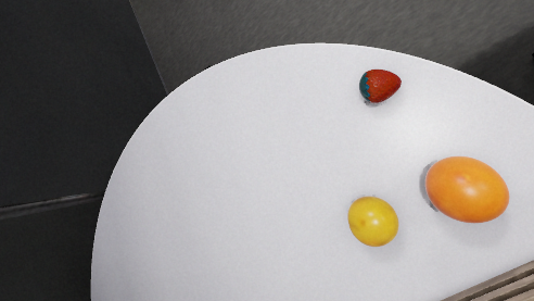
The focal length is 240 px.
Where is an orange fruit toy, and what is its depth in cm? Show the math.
Location: (472, 184)
Endpoints: (467, 156), (467, 222)
Span in the image = 222 − 156 = 66 px
True span ≈ 6.8 cm
Distance from the camera = focal length × true span / span in the image = 240 × 6.8 / 66 = 24.7 cm
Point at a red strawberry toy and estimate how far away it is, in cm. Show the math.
Location: (372, 90)
Endpoints: (380, 69), (380, 102)
Span in the image = 102 − 69 = 33 px
True span ≈ 4.2 cm
Distance from the camera = focal length × true span / span in the image = 240 × 4.2 / 33 = 30.5 cm
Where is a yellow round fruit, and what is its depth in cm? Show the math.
Location: (370, 227)
Endpoints: (373, 196), (373, 246)
Span in the image = 246 − 196 = 50 px
True span ≈ 5.8 cm
Distance from the camera = focal length × true span / span in the image = 240 × 5.8 / 50 = 27.8 cm
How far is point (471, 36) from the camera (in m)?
0.89
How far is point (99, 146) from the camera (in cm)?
100.1
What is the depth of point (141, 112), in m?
1.29
